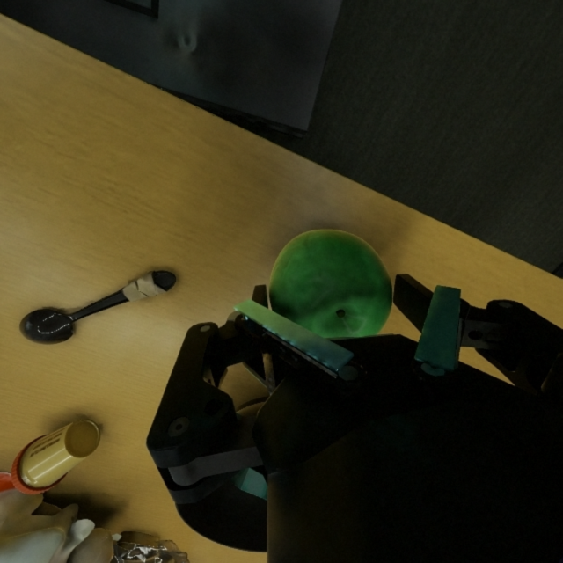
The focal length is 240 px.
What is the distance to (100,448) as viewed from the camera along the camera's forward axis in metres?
0.280

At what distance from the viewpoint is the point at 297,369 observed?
8.2 centimetres

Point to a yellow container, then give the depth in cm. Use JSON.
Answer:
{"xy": [47, 449], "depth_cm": 22.9}

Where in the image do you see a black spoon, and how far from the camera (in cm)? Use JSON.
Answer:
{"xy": [57, 332], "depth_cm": 20.3}

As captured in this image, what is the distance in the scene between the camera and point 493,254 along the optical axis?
192 millimetres

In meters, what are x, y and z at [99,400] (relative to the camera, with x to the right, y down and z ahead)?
(-0.190, 0.124, 0.249)

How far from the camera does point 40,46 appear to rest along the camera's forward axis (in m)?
0.136

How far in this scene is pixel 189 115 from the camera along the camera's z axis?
151 millimetres

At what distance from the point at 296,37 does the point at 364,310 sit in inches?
11.32

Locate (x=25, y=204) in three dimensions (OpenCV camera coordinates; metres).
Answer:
(-0.183, -0.055, 0.171)

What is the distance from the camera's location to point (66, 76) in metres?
0.142

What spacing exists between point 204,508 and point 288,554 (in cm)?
28.7

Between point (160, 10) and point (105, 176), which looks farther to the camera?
point (160, 10)

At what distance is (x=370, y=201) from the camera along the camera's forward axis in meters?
0.174

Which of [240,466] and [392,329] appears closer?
[240,466]

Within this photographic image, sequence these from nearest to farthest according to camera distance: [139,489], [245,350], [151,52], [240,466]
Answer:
[240,466], [245,350], [151,52], [139,489]

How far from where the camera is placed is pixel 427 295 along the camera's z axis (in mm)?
125

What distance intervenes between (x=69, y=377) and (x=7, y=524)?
0.645 feet

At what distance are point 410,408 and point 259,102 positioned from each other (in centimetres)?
31.1
